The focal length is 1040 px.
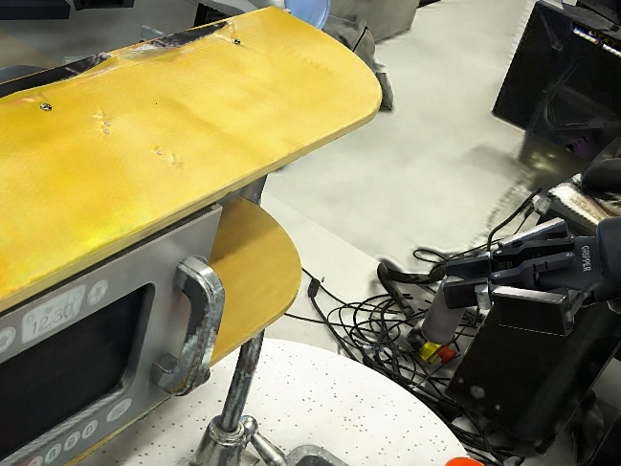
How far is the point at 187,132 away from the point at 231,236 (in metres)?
0.240

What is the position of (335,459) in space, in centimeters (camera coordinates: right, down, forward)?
(2.6, 24.2, 110.6)

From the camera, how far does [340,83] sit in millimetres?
872

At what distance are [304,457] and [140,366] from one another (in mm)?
436

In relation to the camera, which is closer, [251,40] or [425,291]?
[251,40]

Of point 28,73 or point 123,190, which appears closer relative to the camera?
point 123,190

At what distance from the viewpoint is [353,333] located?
2.205 meters

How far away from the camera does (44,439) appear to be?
653 millimetres

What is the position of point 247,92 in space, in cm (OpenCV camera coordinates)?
(-4.9, -10.9, 80.9)

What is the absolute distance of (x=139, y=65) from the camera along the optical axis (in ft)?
2.614

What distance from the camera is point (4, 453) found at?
0.629 metres

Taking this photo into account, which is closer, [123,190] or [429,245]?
[123,190]

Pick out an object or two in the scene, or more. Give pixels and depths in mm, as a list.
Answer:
- faucet [244, 372]: 951 mm
- tap lever [255, 437]: 1044 mm

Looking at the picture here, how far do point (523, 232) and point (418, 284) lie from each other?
1.643 m

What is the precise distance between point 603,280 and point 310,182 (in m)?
2.012

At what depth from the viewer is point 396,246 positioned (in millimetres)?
2614

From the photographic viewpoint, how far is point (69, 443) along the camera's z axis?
67.4 centimetres

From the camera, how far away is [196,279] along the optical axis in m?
0.669
